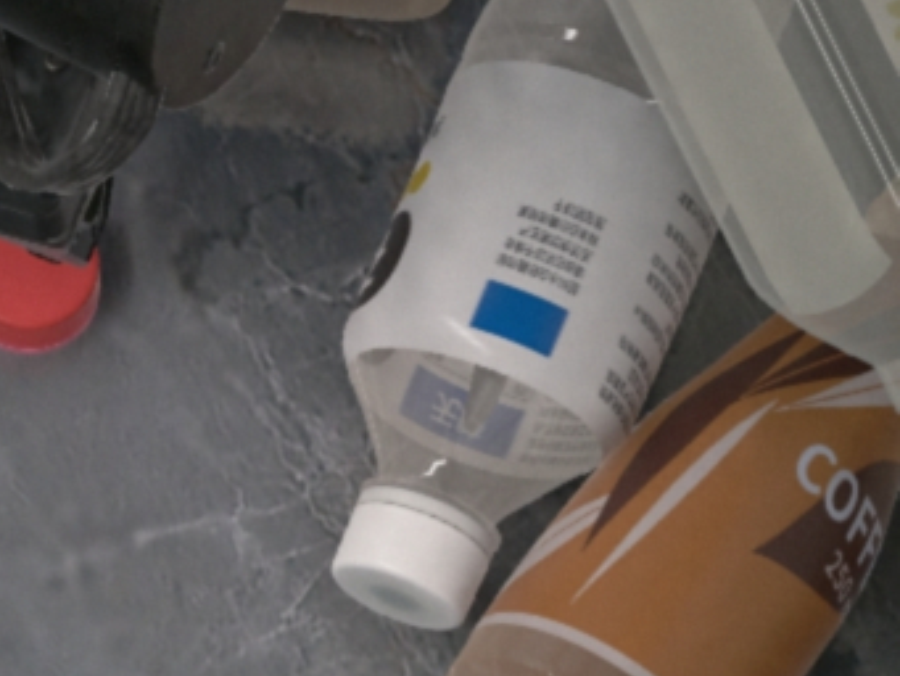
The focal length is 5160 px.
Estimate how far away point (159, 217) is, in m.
1.117
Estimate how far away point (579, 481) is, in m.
1.102
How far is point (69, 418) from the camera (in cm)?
110.1
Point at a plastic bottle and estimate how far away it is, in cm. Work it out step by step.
Pixel: (629, 584)
Edges: (575, 493), (809, 665)
Span in pixels = sqrt((809 - 575)^2 + (665 - 493)^2) = 290 px
Physical span ≈ 5.9 cm
Distance from the camera = focal length * physical span / span in pixels = 5160 * 5.9 / 290 = 105.0 cm
